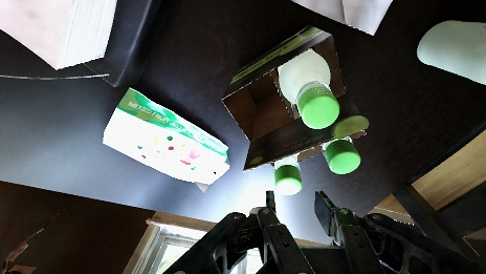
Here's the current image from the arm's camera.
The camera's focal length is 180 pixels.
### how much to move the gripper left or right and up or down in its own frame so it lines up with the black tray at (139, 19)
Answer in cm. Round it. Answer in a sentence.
Shift 17 cm left and 18 cm up.

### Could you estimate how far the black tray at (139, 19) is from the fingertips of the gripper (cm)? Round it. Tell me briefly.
roughly 26 cm

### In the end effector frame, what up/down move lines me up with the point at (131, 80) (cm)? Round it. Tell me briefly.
About 13 cm up.

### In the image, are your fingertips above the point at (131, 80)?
No.

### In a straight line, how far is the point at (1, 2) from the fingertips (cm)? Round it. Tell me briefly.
Around 30 cm, I'd say.

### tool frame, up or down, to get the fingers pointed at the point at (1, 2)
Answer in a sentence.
Shift up.

